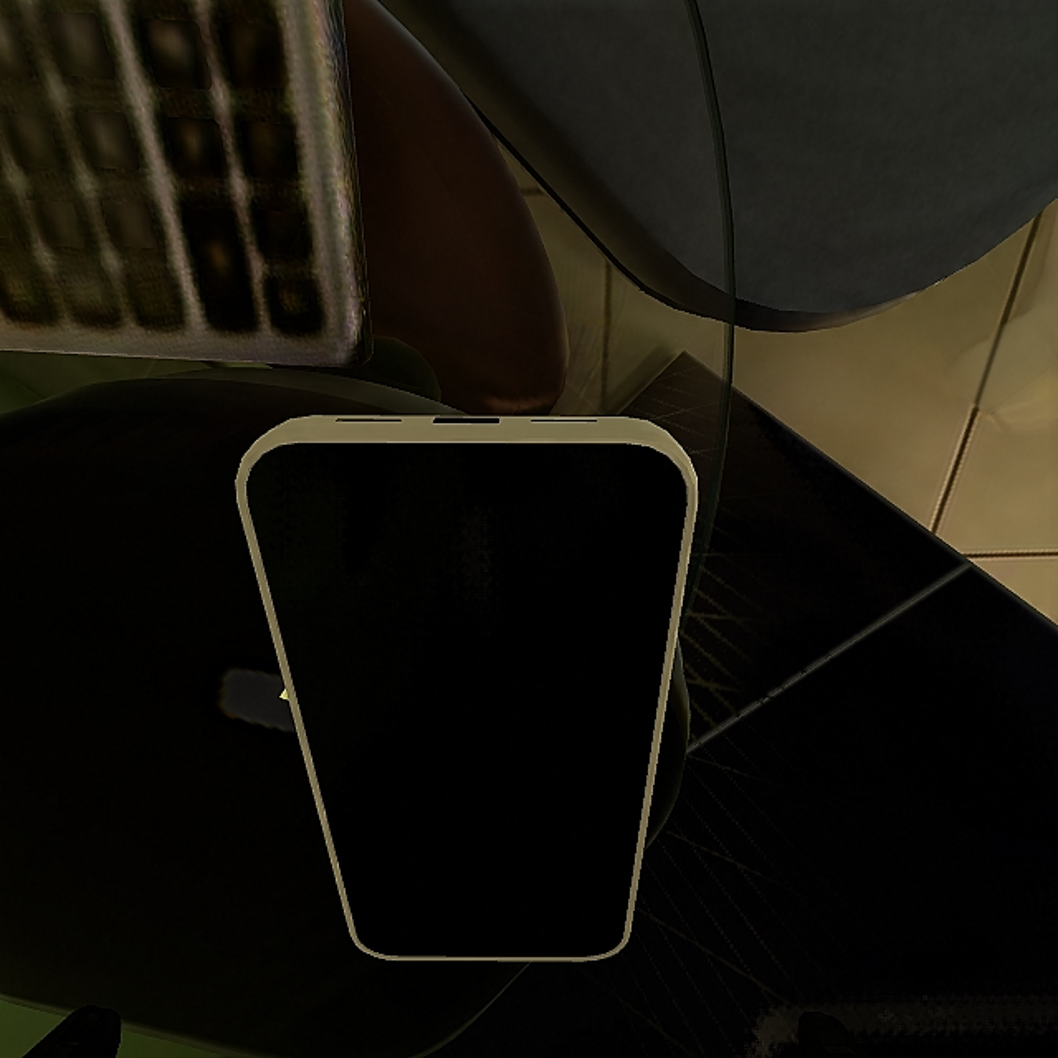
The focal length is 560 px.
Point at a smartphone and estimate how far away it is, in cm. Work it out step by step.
Location: (511, 653)
Edges: (286, 687), (667, 689)
Size in pixels = sqrt((667 - 286)**2 + (689 - 687)**2) = 381 px
Actual size ~ 8.1 cm
Distance from the camera = focal length * actual size / size in pixels = 560 * 8.1 / 381 = 11.9 cm
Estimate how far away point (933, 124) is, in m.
0.282
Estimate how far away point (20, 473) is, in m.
0.108
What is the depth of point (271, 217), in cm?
13.7
